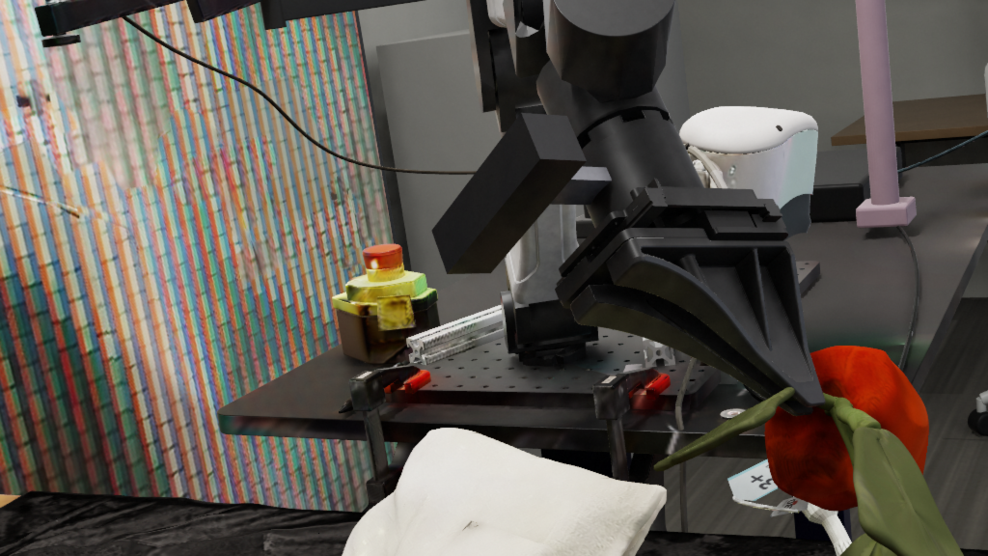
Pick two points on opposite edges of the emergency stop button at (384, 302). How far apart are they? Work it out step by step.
Real size: about 12.1 cm
Endpoints: (380, 244), (390, 363)
Size in the image = sqrt((390 - 380)^2 + (363 - 244)^2) = 119 px
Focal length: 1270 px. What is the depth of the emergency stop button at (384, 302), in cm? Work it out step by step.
Distance = focal length * real size / size in the image = 1270 * 12.1 / 119 = 129.1 cm
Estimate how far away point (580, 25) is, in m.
0.566
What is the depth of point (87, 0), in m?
1.173
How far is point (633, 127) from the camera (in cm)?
61.7
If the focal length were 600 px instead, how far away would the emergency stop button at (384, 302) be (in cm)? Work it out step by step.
Distance = focal length * real size / size in the image = 600 * 12.1 / 119 = 61.0 cm
